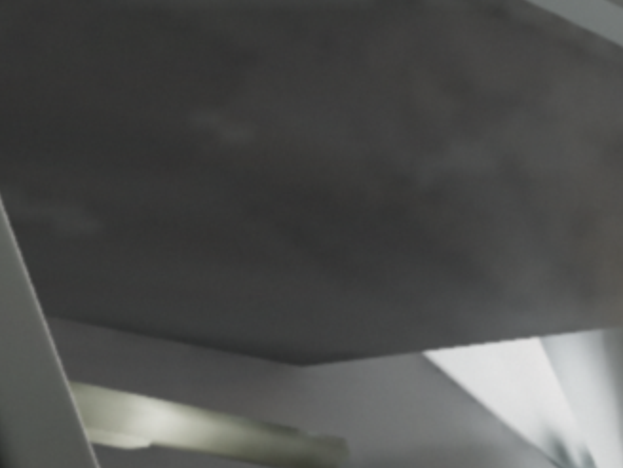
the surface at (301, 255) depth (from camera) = 50.4 cm.
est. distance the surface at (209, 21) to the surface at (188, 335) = 17.9 cm.
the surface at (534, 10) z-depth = 38.2 cm.
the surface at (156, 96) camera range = 40.3 cm.
